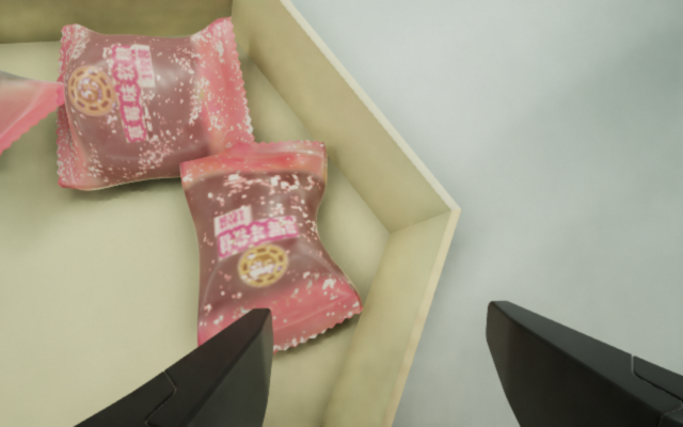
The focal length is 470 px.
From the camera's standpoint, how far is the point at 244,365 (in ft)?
0.273

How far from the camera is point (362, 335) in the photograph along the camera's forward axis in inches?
6.19

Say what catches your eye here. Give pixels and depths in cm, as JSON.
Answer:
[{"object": "pink candy packet", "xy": [258, 243], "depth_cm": 13.5}]

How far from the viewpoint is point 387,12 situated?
0.659 feet

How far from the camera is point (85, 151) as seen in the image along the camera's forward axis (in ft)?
0.482

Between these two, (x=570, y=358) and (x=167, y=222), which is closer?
(x=570, y=358)

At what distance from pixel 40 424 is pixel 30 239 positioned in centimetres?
5.8

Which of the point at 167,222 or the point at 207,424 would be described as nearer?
the point at 207,424

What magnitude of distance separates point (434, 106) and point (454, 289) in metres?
0.075

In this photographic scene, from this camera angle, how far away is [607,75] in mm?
209

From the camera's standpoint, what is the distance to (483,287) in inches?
7.03

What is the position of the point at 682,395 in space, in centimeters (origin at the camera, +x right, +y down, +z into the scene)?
(4.6, 2.5, 6.3)

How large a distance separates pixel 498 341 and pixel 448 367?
73 mm

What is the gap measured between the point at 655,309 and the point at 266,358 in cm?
16.7

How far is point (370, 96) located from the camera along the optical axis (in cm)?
19.0

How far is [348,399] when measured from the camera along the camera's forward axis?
14.7 cm

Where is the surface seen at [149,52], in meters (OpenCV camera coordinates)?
(-0.061, -0.051, 0.148)
